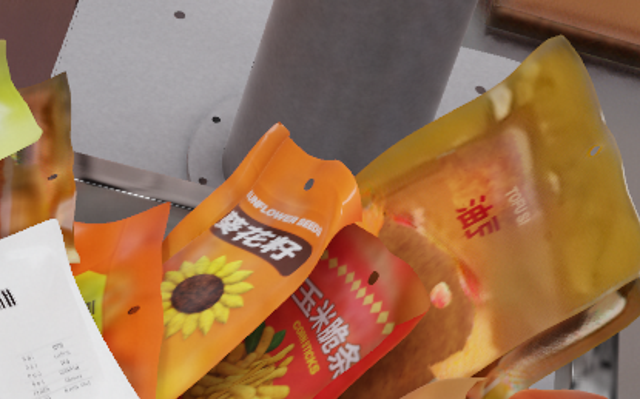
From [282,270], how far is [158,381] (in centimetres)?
9.3

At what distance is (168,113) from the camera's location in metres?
1.568

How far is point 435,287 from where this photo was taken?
0.872 meters

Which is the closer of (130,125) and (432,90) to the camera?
(432,90)

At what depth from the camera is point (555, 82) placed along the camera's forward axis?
0.883 m

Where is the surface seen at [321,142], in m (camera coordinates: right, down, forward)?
(0.001, -0.050, 1.393)

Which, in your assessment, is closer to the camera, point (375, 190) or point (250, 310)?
point (250, 310)

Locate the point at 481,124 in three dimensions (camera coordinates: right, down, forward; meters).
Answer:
(0.093, -0.043, 0.913)

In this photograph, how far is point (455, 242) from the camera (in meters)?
0.880

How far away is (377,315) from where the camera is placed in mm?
866

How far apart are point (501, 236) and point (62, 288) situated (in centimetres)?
24.4

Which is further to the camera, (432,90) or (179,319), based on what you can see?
(432,90)

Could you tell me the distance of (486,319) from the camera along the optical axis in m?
0.842

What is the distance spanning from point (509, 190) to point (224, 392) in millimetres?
198

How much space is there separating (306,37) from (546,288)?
0.557m

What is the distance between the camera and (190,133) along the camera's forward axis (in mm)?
1556

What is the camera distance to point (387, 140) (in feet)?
4.583
